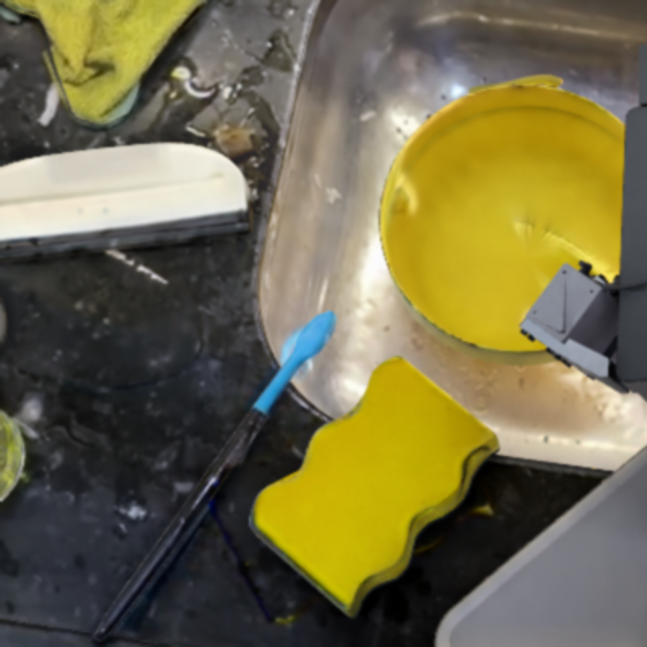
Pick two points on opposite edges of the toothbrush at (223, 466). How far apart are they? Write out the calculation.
Actual size ≈ 19.2 cm
Edge pixels: (102, 640), (331, 312)
Size in the image = √((331 - 102)² + (640 - 312)²) = 400 px
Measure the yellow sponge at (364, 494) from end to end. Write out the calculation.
Actual size ≈ 10.8 cm
Edge pixels: (297, 572), (451, 397)
Size in the image = √((451 - 297)² + (572 - 397)²) = 233 px
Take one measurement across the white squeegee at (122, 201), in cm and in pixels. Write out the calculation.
Actual size ≈ 5.1 cm
Edge pixels: (117, 147), (128, 248)
Size in the image = √((128 - 117)² + (248 - 147)²) = 102 px
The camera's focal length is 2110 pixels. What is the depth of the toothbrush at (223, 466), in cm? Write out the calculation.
Depth = focal length · actual size / size in the image = 2110 · 19.2 / 400 = 101.3 cm
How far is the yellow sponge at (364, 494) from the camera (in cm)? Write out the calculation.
Depth = focal length · actual size / size in the image = 2110 · 10.8 / 233 = 97.8 cm
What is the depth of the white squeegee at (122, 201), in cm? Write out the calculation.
Depth = focal length · actual size / size in the image = 2110 · 5.1 / 102 = 105.5 cm
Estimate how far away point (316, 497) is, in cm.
98.8
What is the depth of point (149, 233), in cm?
105.9
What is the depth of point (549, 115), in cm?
120.5
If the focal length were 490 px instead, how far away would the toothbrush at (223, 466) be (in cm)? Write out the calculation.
Depth = focal length · actual size / size in the image = 490 · 19.2 / 400 = 23.5 cm
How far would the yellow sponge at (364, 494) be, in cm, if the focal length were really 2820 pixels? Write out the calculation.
Depth = focal length · actual size / size in the image = 2820 · 10.8 / 233 = 130.7 cm
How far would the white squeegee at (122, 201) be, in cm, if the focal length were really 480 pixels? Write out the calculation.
Depth = focal length · actual size / size in the image = 480 · 5.1 / 102 = 24.0 cm
